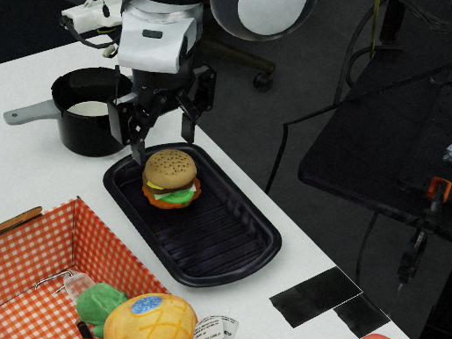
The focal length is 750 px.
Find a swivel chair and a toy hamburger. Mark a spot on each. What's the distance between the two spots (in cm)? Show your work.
Swivel chair: pixel (219, 48), depth ≈ 247.5 cm
Toy hamburger: pixel (172, 168), depth ≈ 95.2 cm
Gap across the image ≈ 47.7 cm
Depth gap = 247.5 − 95.2 = 152.3 cm
Total distance = √(gap across the image² + depth gap²) = √(47.7² + 152.3²) = 159.6 cm
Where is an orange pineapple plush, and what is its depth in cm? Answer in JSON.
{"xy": [152, 320], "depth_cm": 69.4}
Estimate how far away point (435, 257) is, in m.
2.017
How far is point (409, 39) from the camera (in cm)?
133.6
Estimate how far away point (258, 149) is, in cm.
228.1
